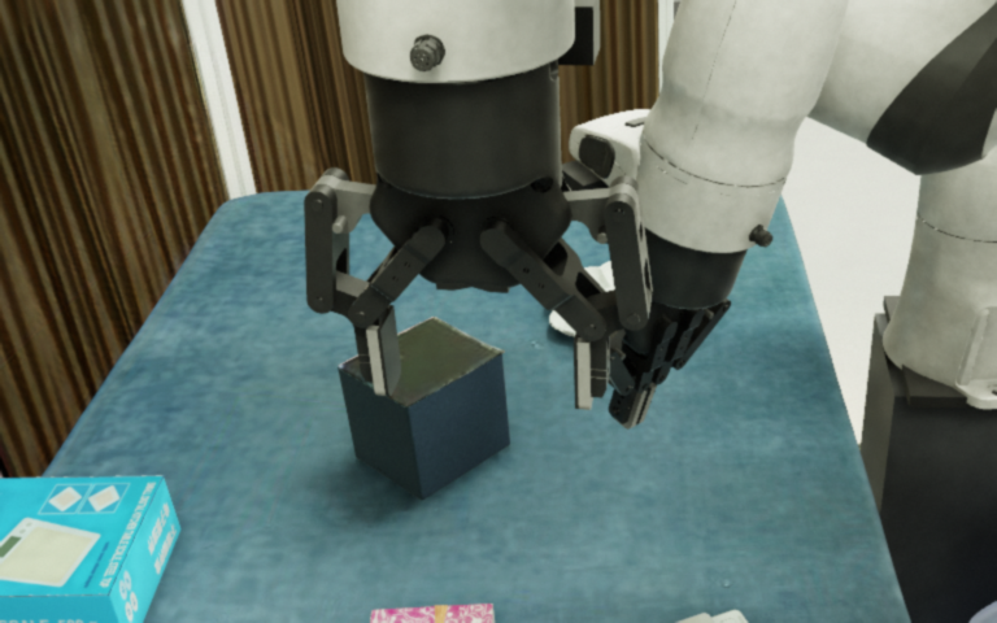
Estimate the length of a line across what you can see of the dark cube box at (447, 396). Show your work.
True size ≈ 15.0 cm
Opposite edges: (354, 446), (503, 367)
Apparent size = √((503 − 354)² + (446 − 367)²) = 169 px
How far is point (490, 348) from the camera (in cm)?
91.0
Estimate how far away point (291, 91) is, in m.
1.678
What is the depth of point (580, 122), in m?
2.050
